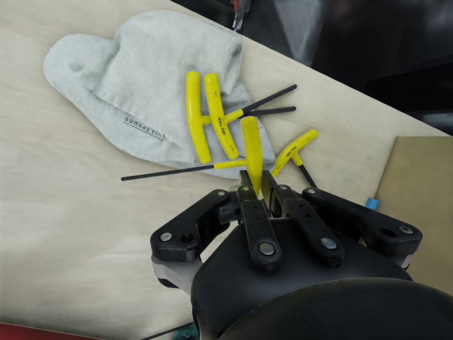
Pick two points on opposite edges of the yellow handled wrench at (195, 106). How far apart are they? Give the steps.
Actual span: about 12.8 cm
Edges: (187, 72), (209, 162)
Apparent span = sqrt((209 - 187)^2 + (162 - 72)^2) = 93 px
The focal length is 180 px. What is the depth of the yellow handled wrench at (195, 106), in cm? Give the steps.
Distance = focal length * actual span / apparent span = 180 * 12.8 / 93 = 24.8 cm
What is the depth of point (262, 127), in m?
0.30
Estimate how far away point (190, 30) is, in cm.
21.8
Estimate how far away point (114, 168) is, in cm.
26.9
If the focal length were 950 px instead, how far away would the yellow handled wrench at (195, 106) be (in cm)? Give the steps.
Distance = focal length * actual span / apparent span = 950 * 12.8 / 93 = 130.8 cm
